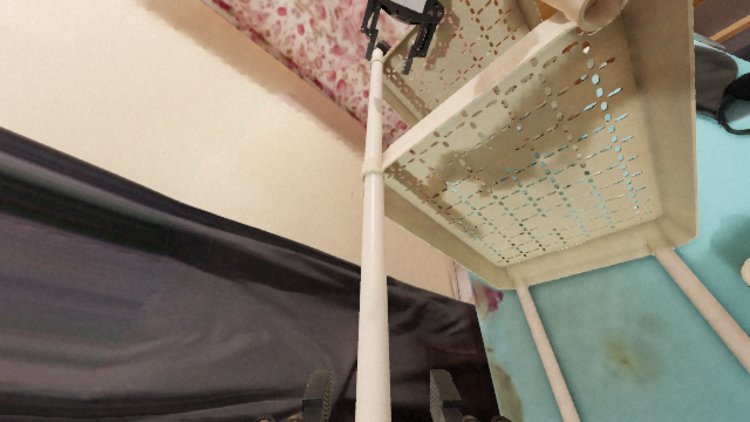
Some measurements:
What is the Euclidean distance from the gripper fingertips to the white frame rod at pixel (374, 324)? In centimetres, please. Format: JSON

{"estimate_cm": 4.5}

How far in the gripper's pointing direction does the spot at pixel (643, 22) lie beyond the fingertips? In centimetres, please. Format: JSON

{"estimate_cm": 5.7}

Quick check: fingertips to the spot at pixel (595, 182), along the approach axis, how far? In centimetres, please. Format: JSON

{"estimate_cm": 18.8}

